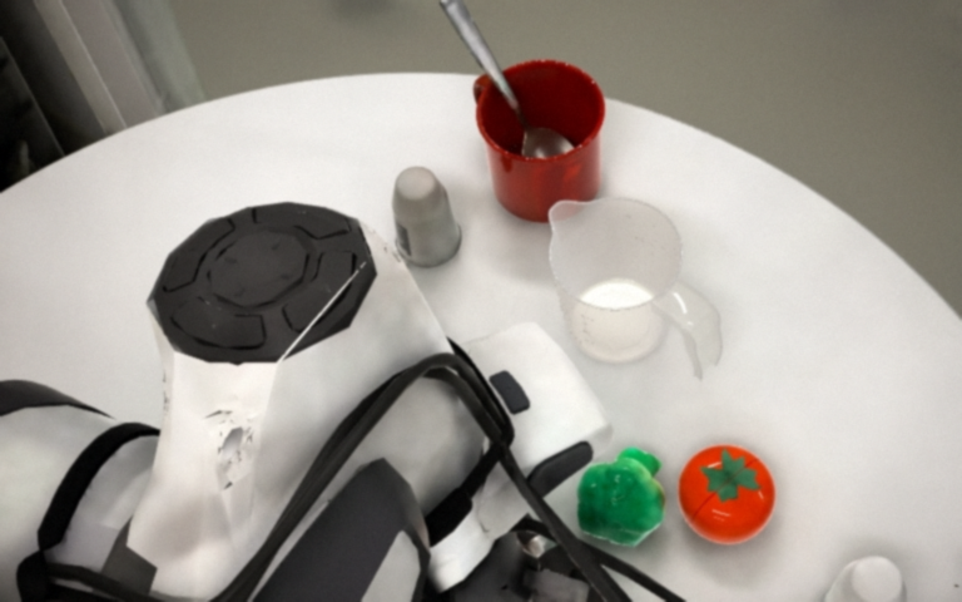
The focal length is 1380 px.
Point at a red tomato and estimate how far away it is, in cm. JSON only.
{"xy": [739, 480], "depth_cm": 81.2}
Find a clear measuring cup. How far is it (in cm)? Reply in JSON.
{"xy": [638, 276], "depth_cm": 93.1}
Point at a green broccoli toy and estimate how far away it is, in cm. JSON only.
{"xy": [621, 492], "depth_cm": 81.0}
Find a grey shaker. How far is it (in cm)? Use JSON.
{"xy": [416, 237], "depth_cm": 93.1}
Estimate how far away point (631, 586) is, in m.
0.830
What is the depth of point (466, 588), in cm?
56.7
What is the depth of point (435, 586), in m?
0.539
